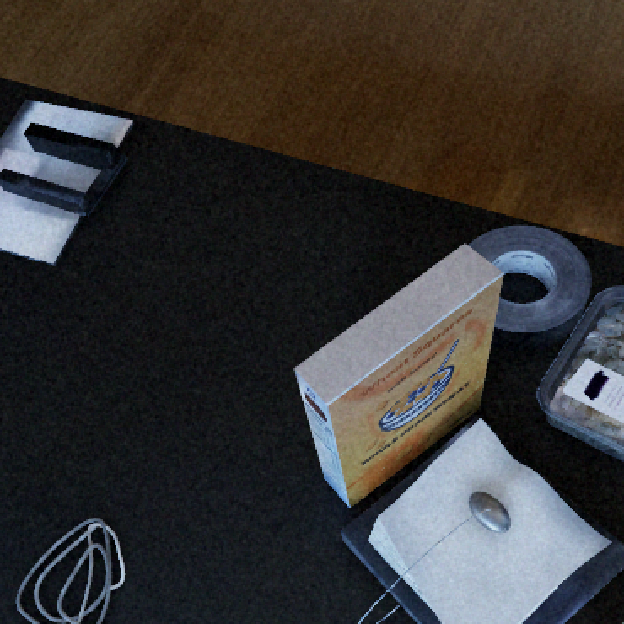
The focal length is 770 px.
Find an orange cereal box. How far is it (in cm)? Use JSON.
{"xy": [388, 358], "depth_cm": 65.9}
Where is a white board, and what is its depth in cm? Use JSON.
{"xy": [56, 177], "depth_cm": 125.3}
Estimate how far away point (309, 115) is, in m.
2.202
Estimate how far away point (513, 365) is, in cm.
93.4
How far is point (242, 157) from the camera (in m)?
1.194
